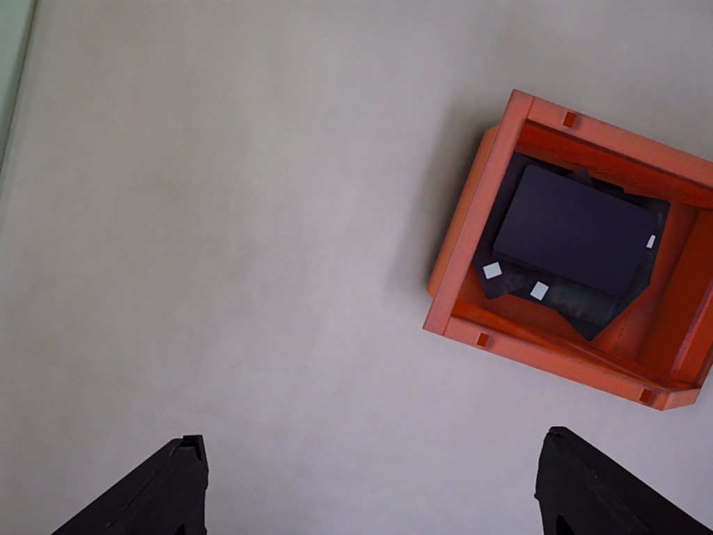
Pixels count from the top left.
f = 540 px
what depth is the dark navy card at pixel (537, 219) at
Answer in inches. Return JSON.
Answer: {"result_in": 13}
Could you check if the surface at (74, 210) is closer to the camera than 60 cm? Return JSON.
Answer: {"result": true}
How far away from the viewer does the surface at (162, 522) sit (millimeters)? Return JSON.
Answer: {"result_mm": 76}
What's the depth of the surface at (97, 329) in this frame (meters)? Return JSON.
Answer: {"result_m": 0.35}
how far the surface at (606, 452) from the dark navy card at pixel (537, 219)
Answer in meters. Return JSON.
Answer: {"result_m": 0.17}
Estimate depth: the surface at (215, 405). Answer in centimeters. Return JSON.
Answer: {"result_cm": 36}
